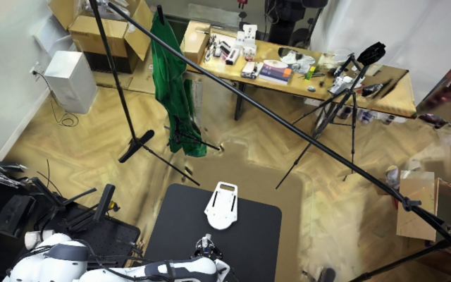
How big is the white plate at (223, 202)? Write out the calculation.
Physical size ≈ 28.5 cm
Opposite edges: (219, 230), (222, 182)
Size in the image = √((222 - 219)² + (230 - 182)²) = 48 px
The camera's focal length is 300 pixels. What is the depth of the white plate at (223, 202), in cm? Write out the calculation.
Distance from the camera = focal length · physical size / size in the image = 300 · 28.5 / 48 = 178.1 cm
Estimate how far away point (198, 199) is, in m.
1.76
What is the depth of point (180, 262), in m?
0.95
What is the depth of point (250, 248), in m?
1.63
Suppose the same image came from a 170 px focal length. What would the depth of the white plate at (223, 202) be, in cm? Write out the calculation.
Distance from the camera = focal length · physical size / size in the image = 170 · 28.5 / 48 = 100.9 cm
